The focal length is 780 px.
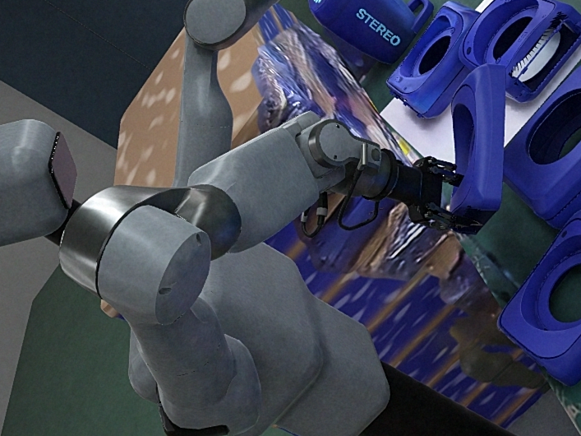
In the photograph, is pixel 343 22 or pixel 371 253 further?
pixel 343 22

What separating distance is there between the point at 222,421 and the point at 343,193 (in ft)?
1.05

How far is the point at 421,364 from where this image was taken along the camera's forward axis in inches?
65.78

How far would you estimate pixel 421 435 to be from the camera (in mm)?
1262

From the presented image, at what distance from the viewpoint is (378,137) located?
69.06 inches

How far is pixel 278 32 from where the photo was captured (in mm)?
2006

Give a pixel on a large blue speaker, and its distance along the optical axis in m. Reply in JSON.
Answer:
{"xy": [361, 9], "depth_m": 1.832}

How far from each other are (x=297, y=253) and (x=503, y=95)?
62.3cm

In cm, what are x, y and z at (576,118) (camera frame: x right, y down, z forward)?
(43.9, -15.2, 120.4)

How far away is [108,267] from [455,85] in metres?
1.09

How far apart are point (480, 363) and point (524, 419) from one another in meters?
0.15

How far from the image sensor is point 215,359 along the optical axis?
31.88 inches

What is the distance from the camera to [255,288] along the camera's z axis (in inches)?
42.95

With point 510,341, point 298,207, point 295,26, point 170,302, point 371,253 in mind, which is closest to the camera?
point 170,302

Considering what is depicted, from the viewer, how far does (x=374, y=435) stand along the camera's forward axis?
1248 mm

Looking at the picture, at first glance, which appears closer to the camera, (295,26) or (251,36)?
(251,36)

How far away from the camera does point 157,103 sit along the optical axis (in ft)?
7.34

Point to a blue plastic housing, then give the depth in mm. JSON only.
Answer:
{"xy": [495, 41], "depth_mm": 1464}

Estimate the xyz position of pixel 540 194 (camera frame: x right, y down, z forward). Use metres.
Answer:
(0.350, -0.033, 1.096)
